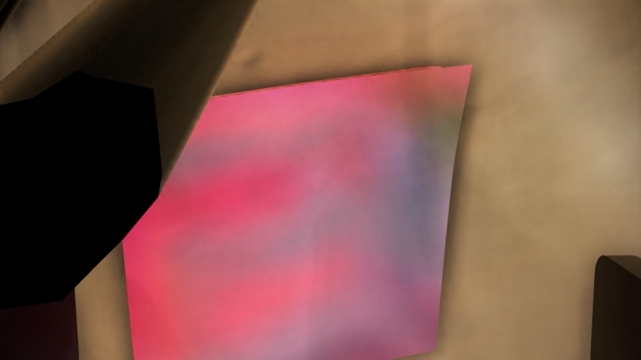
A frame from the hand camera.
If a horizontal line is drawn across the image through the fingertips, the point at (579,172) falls above it.
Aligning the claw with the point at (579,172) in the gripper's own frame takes 4.9 cm right and 2.0 cm up.
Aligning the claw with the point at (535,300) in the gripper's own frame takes 4.2 cm right and 0.7 cm down.
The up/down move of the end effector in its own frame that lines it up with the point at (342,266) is 0.3 cm up.
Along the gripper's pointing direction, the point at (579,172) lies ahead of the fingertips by 1.3 cm.
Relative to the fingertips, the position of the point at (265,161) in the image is higher.
